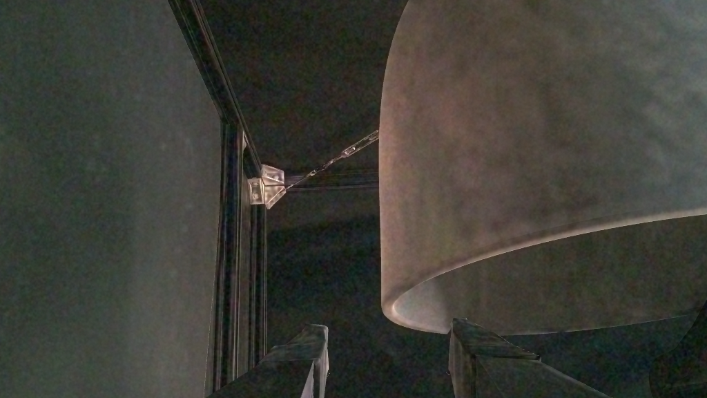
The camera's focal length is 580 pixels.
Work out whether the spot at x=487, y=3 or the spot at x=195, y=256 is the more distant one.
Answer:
The spot at x=195, y=256
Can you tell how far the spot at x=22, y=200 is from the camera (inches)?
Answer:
About 10.1 in
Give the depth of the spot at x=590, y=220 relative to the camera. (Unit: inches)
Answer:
About 4.2 in
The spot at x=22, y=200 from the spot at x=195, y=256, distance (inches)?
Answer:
About 10.6 in
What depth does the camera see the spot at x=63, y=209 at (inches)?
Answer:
About 11.4 in
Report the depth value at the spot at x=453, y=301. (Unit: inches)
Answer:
About 8.1 in
